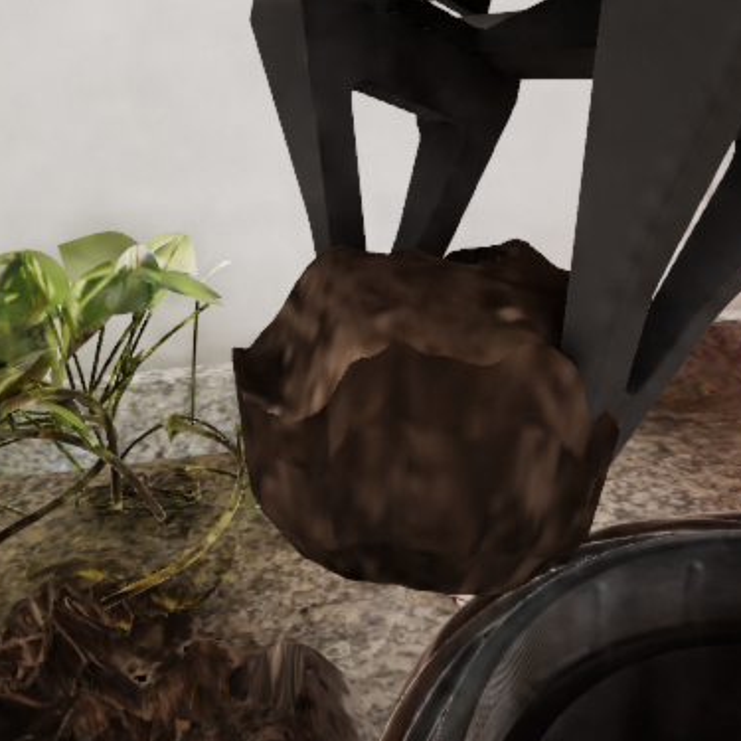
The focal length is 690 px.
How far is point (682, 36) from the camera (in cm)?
7.7
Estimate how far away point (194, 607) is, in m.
0.40
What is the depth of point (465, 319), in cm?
10.6
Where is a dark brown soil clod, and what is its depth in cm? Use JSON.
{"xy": [368, 400], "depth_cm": 10.8}
